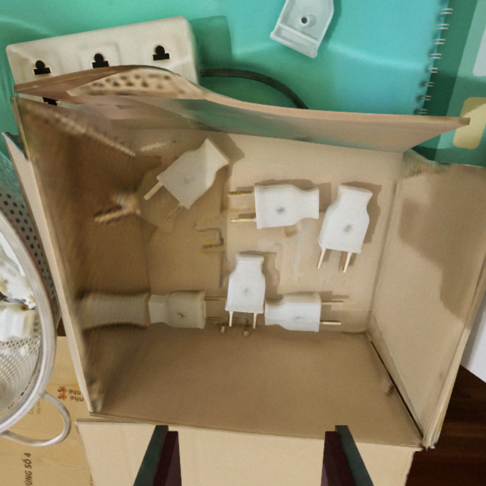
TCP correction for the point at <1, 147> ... 16.6 centimeters left, 8.6 centimeters up
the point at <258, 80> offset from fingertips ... 0.7 centimeters right, 12.5 centimeters up, 15.0 centimeters forward
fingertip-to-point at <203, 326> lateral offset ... 3.3 centimeters left
